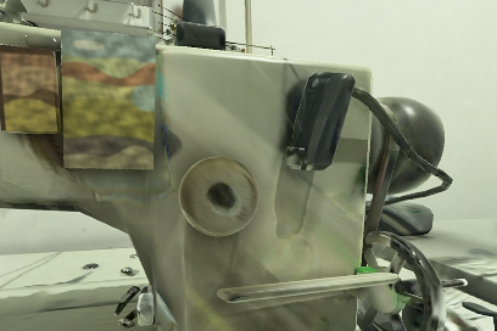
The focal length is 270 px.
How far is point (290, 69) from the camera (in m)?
0.163
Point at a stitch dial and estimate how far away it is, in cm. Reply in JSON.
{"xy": [229, 185], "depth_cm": 14.1}
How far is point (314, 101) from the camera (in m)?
0.157
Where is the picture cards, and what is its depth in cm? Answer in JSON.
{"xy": [95, 141], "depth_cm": 14.3}
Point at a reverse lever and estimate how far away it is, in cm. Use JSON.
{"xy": [363, 284], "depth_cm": 15.7}
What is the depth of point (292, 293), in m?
0.147
